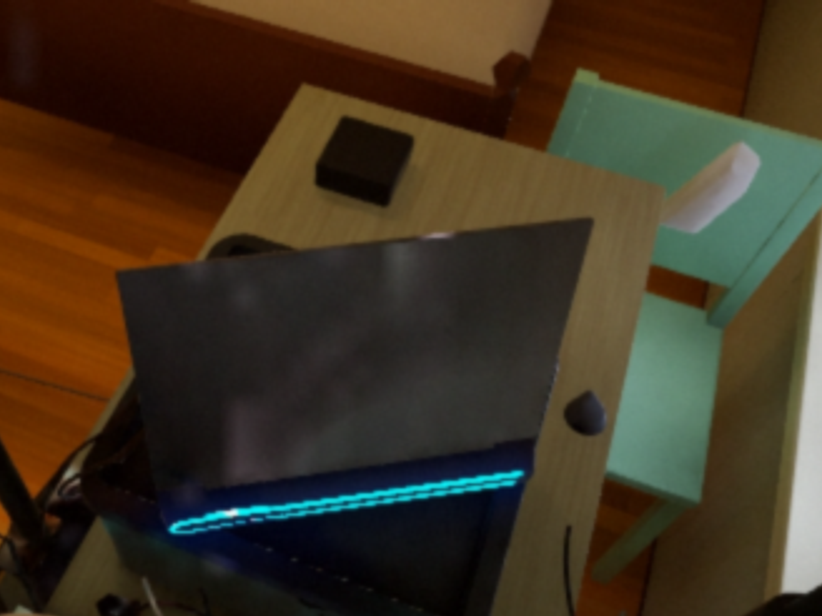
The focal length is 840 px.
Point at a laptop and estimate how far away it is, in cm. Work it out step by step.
Position in the image: (377, 324)
Edge pixels: (140, 403), (558, 355)
Size in pixels = sqrt((558 - 140)^2 + (403 - 355)^2) = 421 px
Physical size ≈ 34.8 cm
Depth = focal length * physical size / size in pixels = 840 * 34.8 / 421 = 69.4 cm
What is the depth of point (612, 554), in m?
1.708
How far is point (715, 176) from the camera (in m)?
1.291
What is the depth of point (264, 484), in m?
0.754
